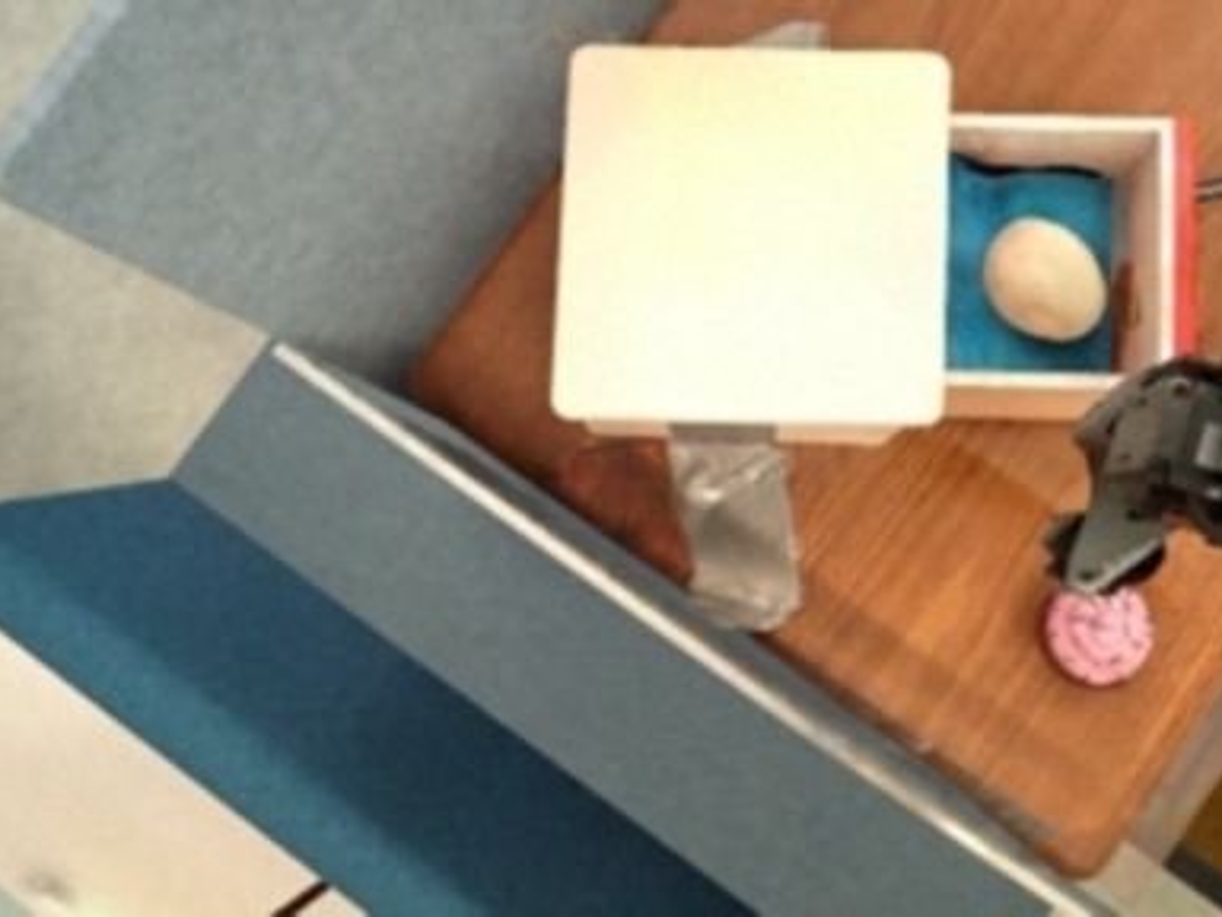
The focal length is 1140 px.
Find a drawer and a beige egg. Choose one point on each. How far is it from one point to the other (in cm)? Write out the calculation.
Drawer: at (1166, 297), depth ≈ 45.9 cm
Beige egg: at (1061, 307), depth ≈ 47.3 cm
Gap across the image ≈ 3.8 cm
Depth gap = 47.3 - 45.9 = 1.4 cm
Distance = sqrt(gap across the image^2 + depth gap^2) = sqrt(3.8^2 + 1.4^2) = 4.0 cm
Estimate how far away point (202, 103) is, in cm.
31.7
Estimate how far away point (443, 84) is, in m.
0.43
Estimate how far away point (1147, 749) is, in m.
0.53
